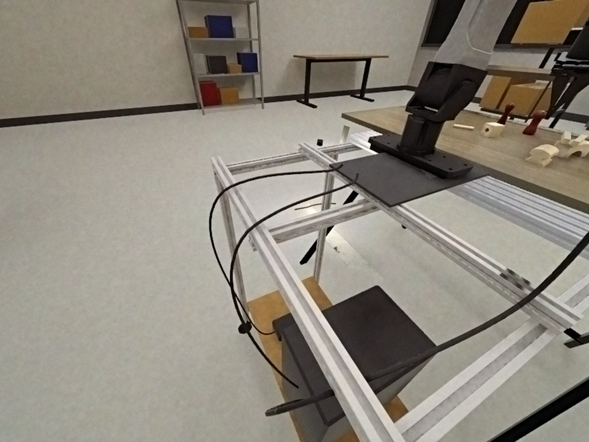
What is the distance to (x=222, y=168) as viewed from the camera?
44.4 centimetres

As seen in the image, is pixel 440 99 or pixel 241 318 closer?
pixel 241 318

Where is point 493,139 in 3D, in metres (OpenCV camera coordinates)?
(0.495, -0.204, 0.600)

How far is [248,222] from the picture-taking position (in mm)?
304

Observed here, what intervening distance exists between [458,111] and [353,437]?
0.728 meters

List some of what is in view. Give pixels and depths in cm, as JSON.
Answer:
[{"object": "light wooden round topped block", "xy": [543, 156], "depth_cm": 46.9}]

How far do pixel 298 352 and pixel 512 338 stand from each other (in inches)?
11.88

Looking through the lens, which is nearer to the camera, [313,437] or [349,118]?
[313,437]

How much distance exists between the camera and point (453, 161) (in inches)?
16.92

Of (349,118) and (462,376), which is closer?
(462,376)

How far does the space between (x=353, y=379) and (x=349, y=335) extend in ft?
0.960

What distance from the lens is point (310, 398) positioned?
17.8 centimetres

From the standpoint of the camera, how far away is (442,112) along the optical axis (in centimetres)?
39.1

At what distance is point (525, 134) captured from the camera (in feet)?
2.092

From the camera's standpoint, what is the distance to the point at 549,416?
54.6 cm

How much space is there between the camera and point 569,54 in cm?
47.1

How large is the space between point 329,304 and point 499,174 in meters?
0.601

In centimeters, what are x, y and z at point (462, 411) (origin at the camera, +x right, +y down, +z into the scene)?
(12.1, 13.9, 17.2)
